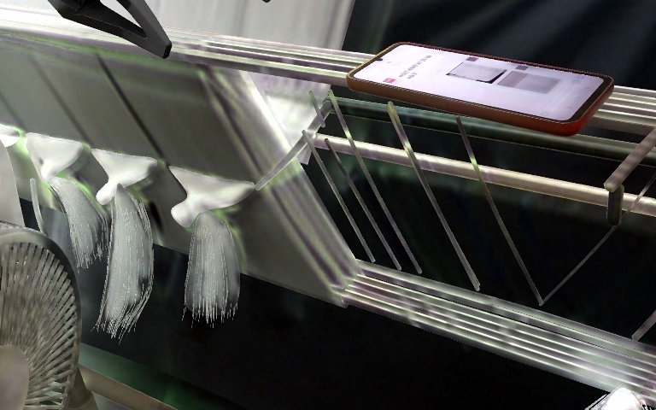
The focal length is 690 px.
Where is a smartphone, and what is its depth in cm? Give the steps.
Pixel: (505, 88)
Endpoints: (355, 67), (599, 108)
Span in the image = √((599 - 355)² + (108 - 67)²) = 247 px
Actual span ≈ 16.9 cm
Depth = focal length × actual span / span in the image = 690 × 16.9 / 247 = 47.2 cm
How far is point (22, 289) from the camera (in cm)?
62.9
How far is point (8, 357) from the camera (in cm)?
62.2
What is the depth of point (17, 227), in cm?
61.6
